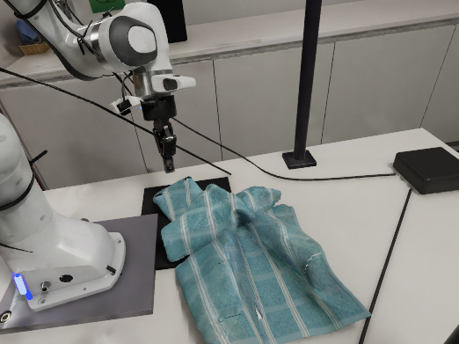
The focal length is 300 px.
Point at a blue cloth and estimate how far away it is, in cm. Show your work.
Position in the image: (285, 304)
Opposite edges: (181, 287), (306, 234)
Size in the image = √((306 - 181)² + (287 - 234)²) = 136 px
True size ≈ 25.0 cm
Distance from the camera = focal length · true size / size in the image = 300 · 25.0 / 136 = 55.1 cm
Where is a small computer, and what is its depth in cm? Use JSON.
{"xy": [434, 167], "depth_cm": 69.6}
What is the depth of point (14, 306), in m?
0.565
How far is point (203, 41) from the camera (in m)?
1.490
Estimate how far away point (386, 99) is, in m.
1.642
